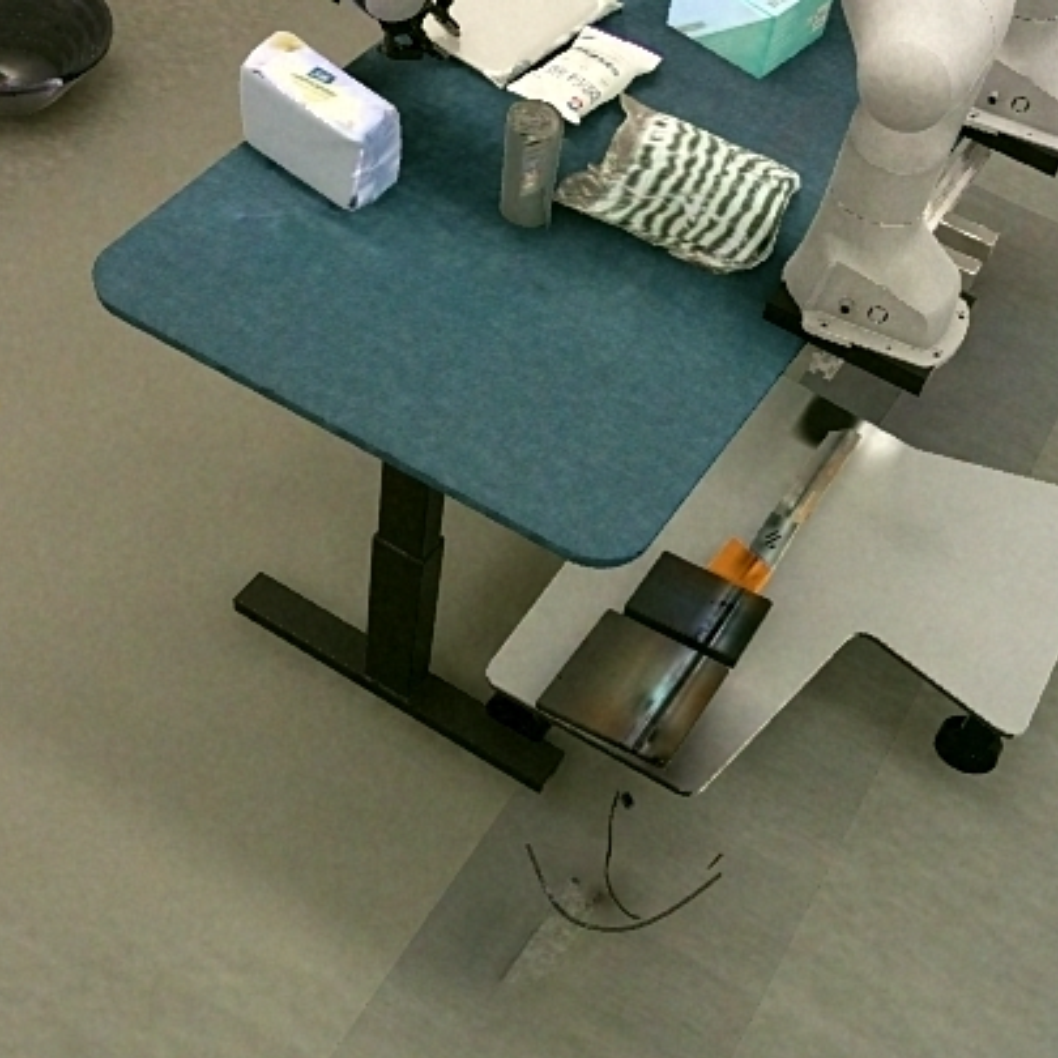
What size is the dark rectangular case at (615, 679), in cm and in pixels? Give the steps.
Physical size: about 19.9 cm
Edge pixels: (569, 656), (696, 720)
Size in the image = sqrt((696 - 569)^2 + (720 - 656)^2) = 142 px
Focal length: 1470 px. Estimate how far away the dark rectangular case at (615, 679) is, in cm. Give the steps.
Distance = focal length * physical size / size in the image = 1470 * 19.9 / 142 = 206.0 cm
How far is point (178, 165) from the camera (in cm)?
284.8
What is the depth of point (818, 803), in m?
2.222
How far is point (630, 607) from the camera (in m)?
2.120
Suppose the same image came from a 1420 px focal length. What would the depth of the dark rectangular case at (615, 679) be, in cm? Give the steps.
Distance = focal length * physical size / size in the image = 1420 * 19.9 / 142 = 199.0 cm
